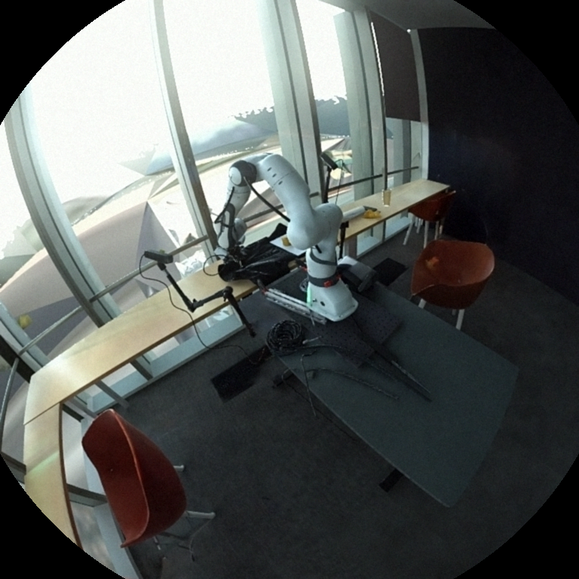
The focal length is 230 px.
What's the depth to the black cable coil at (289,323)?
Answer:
934 mm
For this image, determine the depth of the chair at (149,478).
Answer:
495 mm
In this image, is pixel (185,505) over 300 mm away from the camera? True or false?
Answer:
True
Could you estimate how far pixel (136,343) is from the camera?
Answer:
1001 mm
